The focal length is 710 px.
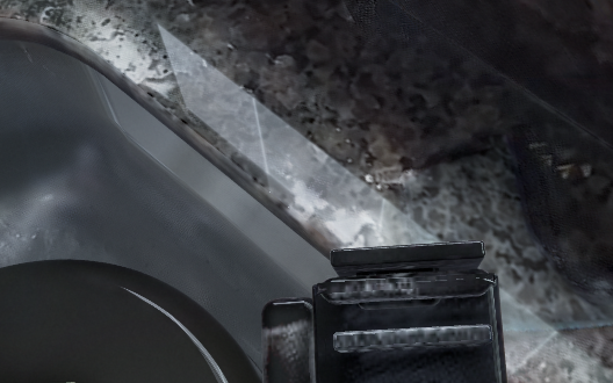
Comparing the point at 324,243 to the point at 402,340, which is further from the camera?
the point at 324,243

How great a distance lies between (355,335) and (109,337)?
0.236 metres

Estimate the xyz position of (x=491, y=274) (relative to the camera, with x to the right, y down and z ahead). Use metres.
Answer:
(0.025, 0.011, 0.095)

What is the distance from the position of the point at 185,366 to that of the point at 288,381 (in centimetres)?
20.6

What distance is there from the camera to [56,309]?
1.032 ft

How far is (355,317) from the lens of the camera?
10.2cm

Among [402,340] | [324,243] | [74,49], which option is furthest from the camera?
[74,49]

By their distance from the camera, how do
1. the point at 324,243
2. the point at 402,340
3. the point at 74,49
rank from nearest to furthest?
the point at 402,340 < the point at 324,243 < the point at 74,49

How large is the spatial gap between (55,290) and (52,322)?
0.014 meters

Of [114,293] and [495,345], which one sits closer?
[495,345]

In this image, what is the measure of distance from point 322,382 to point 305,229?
7.13 inches

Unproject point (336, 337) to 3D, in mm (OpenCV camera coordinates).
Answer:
(4, 19, 94)

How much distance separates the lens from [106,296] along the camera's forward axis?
0.315 meters

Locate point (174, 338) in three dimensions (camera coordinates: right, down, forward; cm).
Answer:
(-5.7, 6.3, 30.5)

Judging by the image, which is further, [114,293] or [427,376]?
[114,293]

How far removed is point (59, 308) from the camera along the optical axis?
315 mm

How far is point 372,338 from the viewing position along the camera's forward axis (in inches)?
3.69

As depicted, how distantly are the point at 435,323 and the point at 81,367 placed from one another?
23.8cm

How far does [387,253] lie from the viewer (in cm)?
9.6

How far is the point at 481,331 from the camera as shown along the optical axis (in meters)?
0.092

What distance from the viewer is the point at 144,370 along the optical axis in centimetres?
30.0

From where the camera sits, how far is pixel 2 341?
31.0 cm
